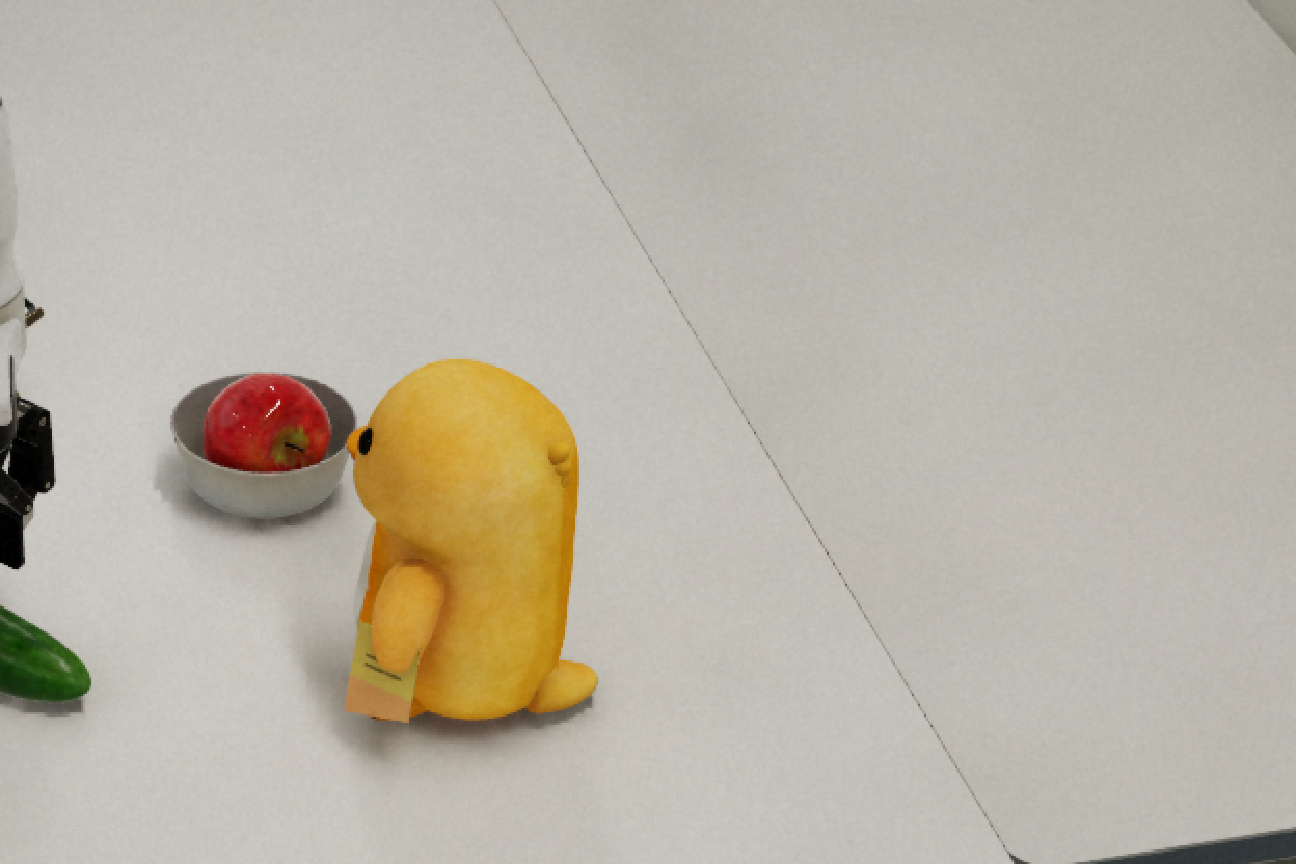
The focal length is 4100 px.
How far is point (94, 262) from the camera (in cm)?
286.7
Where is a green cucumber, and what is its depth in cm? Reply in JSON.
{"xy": [15, 661], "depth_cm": 244.8}
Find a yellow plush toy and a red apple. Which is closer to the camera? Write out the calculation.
Yellow plush toy: at (489, 528), depth ≈ 235.6 cm
Red apple: at (291, 426), depth ≈ 259.8 cm
Comparison: 235.6 < 259.8
Closer: yellow plush toy
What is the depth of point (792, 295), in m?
2.882
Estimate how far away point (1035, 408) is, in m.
2.786
